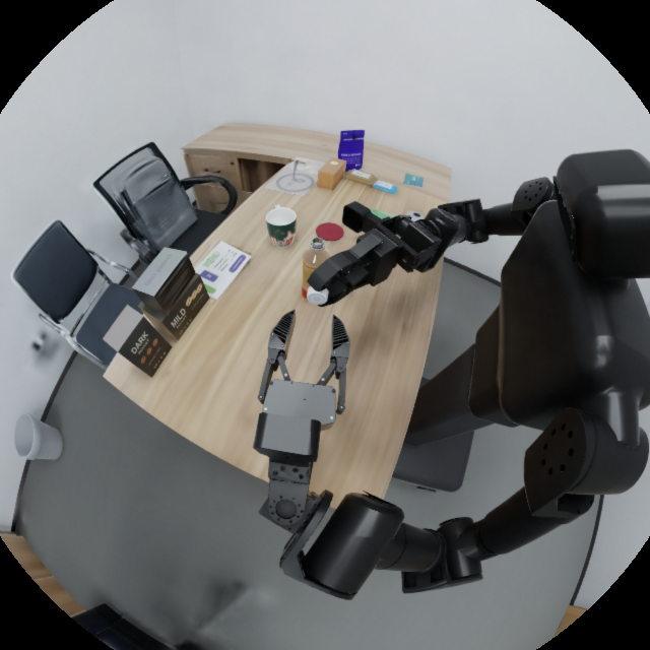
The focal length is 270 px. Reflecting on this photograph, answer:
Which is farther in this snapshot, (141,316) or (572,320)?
(141,316)

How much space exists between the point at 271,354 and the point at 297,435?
159mm

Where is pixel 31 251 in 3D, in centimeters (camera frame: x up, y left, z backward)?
(35.2, 139.9, -68.0)

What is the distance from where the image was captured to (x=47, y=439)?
0.84m

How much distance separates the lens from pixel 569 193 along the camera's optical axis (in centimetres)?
17.1

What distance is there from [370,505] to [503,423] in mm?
375

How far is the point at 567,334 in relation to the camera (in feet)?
0.67

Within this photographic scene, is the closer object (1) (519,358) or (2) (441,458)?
(1) (519,358)

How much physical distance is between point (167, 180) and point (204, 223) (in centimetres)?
34.1

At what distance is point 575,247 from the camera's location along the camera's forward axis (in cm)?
18.5

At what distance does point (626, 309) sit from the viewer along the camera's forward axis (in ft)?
0.55

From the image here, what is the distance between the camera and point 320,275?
14.46 inches

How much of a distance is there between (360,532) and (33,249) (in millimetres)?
1612

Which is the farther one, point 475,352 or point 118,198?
point 118,198

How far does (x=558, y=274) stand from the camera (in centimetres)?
24.1

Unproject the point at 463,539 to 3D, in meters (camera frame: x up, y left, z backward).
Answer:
(-0.350, -0.226, -0.294)

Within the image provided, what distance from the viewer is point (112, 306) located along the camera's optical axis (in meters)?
1.14
